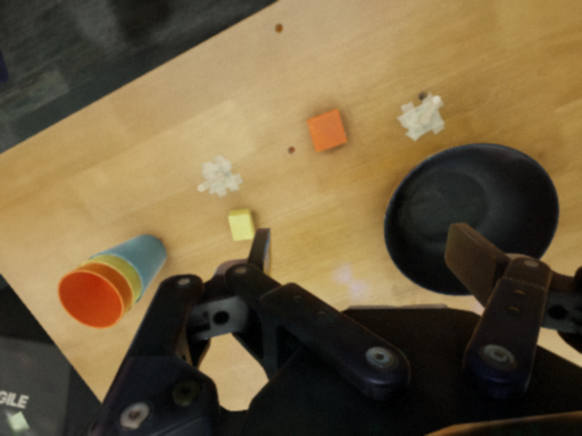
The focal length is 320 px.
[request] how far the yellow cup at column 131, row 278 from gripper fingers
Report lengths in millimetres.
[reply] 303 millimetres, roughly.
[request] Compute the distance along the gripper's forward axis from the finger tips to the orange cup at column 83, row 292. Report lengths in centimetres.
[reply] Roughly 17.0 centimetres.
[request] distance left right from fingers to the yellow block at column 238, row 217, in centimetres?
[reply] Should be 10.1 centimetres to the left.
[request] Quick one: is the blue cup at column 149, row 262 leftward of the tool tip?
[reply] yes
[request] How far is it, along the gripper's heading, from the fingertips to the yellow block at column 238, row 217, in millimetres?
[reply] The yellow block at column 238, row 217: 222 millimetres.
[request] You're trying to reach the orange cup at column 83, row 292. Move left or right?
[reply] Left, I think.
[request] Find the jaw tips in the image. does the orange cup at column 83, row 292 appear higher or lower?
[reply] In the image, the orange cup at column 83, row 292 appears lower than the jaw tips.
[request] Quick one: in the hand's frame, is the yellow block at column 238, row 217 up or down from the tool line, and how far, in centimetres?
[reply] It's 8.2 centimetres down.
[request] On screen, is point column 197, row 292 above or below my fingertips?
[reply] Point column 197, row 292 appears below the fingertips in the picture.
